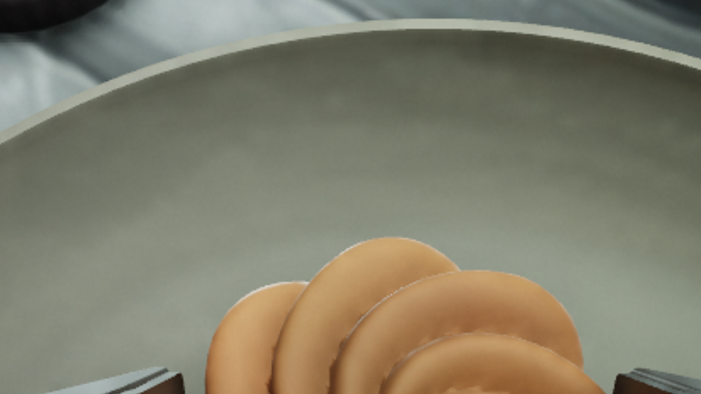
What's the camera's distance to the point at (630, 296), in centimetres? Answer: 16.3 cm.
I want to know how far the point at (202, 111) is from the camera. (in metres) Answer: Its depth is about 0.158 m.
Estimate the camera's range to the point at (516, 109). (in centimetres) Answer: It's 16.2 cm away.
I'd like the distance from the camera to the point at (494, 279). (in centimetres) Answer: About 10.9 cm from the camera.
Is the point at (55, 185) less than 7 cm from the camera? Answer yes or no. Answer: No
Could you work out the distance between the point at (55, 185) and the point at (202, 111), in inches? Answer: It's about 0.8 in.
